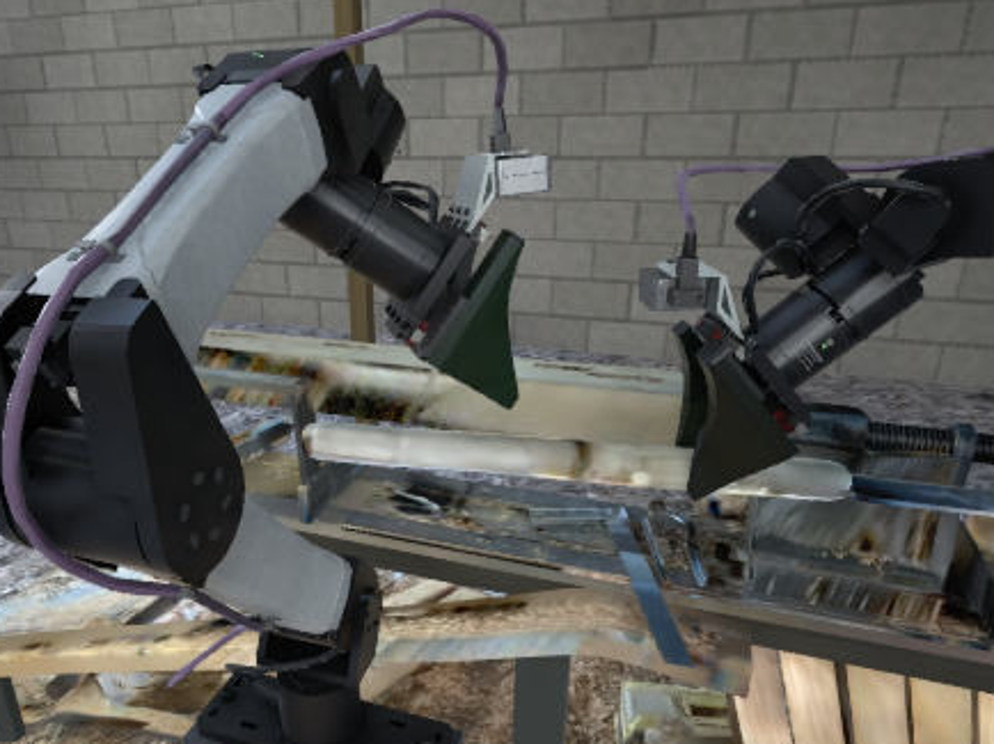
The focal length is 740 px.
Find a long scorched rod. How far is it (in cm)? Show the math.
Position in the image: (546, 463)
Opposite edges: (302, 437), (689, 469)
Apparent size = √((689 − 302)² + (469 − 437)²) = 388 px
Actual size ≈ 29.5 cm
Distance = focal length × actual size ÷ apparent size = 740 × 29.5 ÷ 388 = 56.3 cm
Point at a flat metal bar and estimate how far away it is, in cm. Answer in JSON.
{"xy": [624, 534], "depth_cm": 85.9}
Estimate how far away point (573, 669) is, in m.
1.738
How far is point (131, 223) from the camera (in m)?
0.314
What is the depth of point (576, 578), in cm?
80.4
